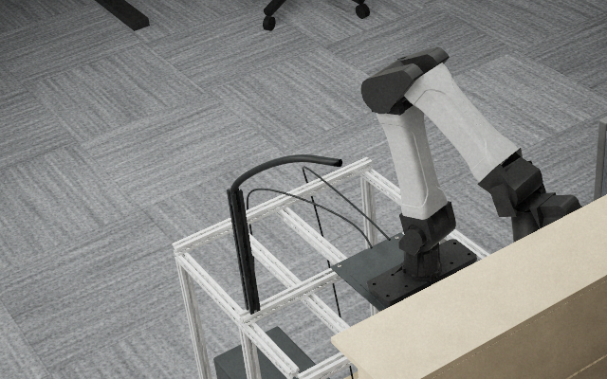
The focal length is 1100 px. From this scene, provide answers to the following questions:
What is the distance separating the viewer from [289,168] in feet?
11.323

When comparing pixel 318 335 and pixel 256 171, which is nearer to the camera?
pixel 256 171

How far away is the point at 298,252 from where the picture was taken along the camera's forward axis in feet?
10.158

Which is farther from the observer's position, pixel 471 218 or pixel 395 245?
pixel 471 218

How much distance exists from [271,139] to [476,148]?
1976mm

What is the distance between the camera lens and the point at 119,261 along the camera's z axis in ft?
10.305

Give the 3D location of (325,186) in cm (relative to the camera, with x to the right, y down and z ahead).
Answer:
(4.6, -0.7, 224.8)

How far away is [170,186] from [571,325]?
2280 millimetres

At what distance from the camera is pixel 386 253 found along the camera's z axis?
6.633 ft

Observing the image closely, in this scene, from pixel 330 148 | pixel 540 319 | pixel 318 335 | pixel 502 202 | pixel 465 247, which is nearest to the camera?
pixel 540 319

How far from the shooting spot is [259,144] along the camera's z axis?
141.01 inches

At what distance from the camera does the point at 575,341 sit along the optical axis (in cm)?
129.7

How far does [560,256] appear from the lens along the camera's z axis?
4.281 feet

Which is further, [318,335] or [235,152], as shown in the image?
[235,152]

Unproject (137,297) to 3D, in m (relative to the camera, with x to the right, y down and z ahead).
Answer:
(-0.452, 0.294, 3.001)

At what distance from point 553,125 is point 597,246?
226.0cm

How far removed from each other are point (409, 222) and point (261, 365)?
0.558 meters

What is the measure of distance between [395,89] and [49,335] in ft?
5.100

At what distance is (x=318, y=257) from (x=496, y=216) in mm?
530

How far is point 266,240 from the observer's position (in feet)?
10.356

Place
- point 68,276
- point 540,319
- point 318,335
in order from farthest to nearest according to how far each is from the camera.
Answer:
point 68,276
point 318,335
point 540,319

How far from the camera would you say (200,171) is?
3.485 meters

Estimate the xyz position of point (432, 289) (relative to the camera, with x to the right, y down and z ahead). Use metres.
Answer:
(0.150, 0.116, 1.277)
